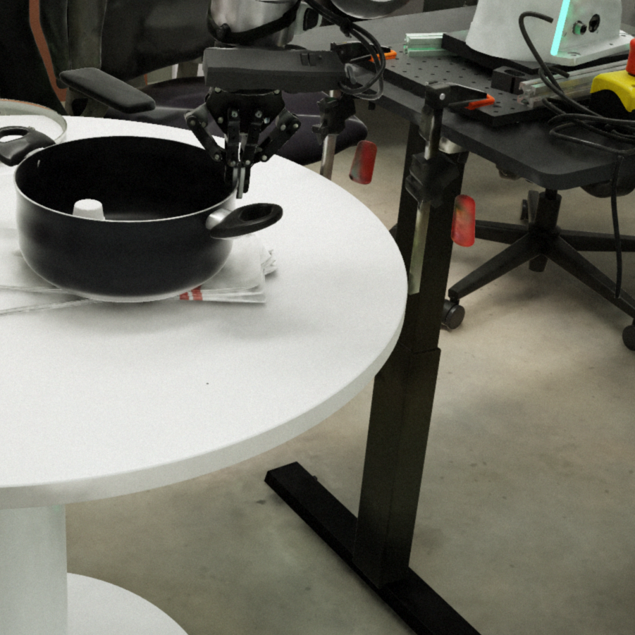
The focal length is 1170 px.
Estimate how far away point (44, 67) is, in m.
2.551
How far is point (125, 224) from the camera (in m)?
1.163
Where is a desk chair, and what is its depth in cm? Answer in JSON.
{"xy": [566, 244], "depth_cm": 274.0}
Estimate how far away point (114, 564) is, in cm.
192.6
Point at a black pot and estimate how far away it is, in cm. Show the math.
Position in the image: (140, 245)
Opposite edges: (15, 209), (262, 229)
Size in the image = sqrt((262 - 15)^2 + (229 - 209)^2) = 248 px
True size ≈ 26.4 cm
Distance = focal length * true size / size in the image = 1170 * 26.4 / 248 = 124.5 cm
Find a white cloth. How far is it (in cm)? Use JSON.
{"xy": [24, 303], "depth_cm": 122.9}
